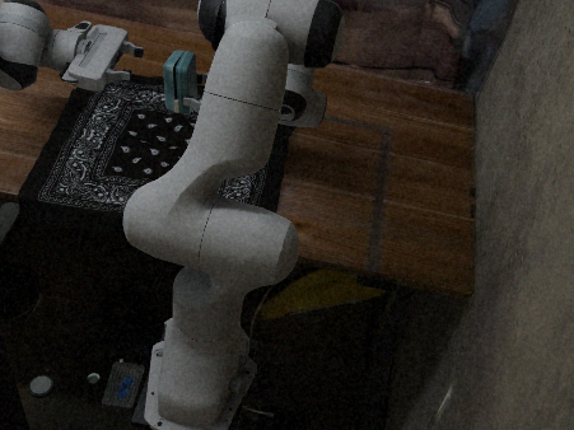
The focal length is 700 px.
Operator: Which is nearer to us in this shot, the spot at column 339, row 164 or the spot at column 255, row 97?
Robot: The spot at column 255, row 97
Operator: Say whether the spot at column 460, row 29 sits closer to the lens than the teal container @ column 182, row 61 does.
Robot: No
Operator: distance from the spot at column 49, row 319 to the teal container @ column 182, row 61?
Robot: Around 3.9 ft
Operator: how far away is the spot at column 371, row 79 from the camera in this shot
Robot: Around 6.4 ft
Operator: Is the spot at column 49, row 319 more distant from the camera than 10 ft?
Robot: No
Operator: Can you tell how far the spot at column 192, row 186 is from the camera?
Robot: Around 3.1 ft
